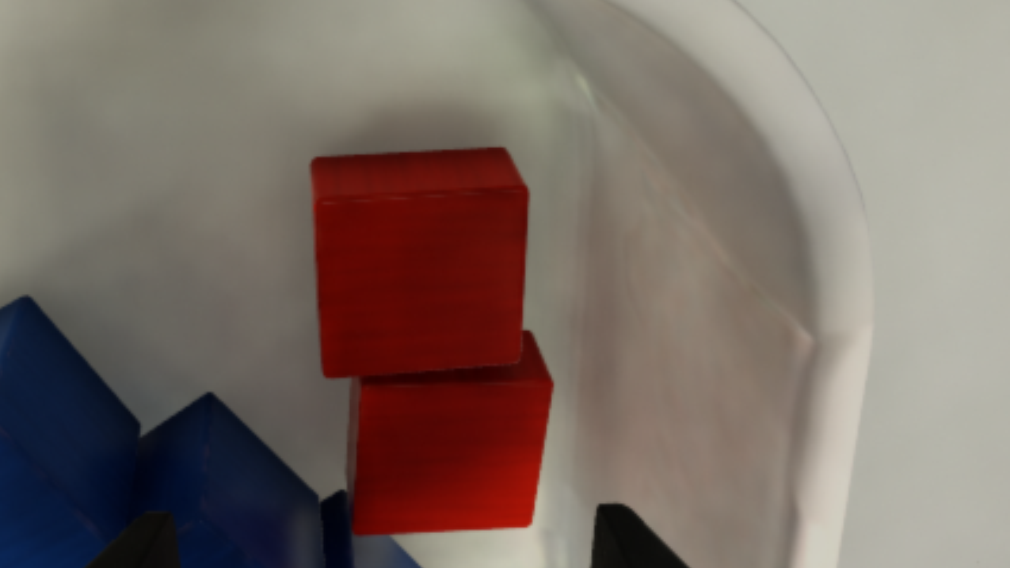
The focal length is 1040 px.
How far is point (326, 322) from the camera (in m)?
0.16
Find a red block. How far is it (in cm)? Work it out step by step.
Position in the image: (393, 217)
Opposite edges: (417, 152), (429, 370)
Size in the image = sqrt((429 - 417)**2 + (370 - 152)**2) = 218 px
True size ~ 3.4 cm
Depth = focal length * true size / size in the image = 1040 * 3.4 / 218 = 16.2 cm
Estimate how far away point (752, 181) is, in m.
0.11
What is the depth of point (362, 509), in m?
0.17
